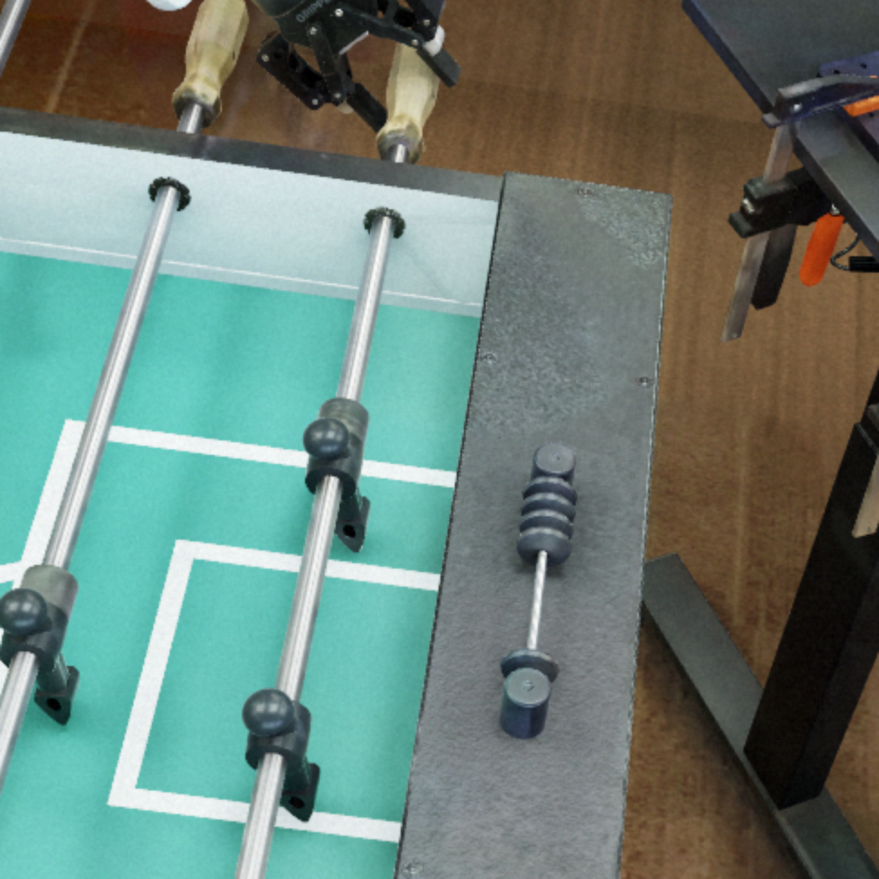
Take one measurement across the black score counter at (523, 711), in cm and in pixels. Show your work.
Physical size ≈ 3.9 cm
Opposite edges: (519, 738), (530, 669)
Size in pixels = √((530 − 519)² + (738 − 669)²) = 70 px
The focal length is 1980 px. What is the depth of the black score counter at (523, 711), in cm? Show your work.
Distance = focal length × physical size ÷ size in pixels = 1980 × 3.9 ÷ 70 = 110.3 cm
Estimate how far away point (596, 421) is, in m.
1.225
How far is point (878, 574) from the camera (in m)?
1.708
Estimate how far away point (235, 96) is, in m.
2.655
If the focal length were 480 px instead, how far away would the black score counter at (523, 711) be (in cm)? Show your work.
Distance = focal length × physical size ÷ size in pixels = 480 × 3.9 ÷ 70 = 26.7 cm
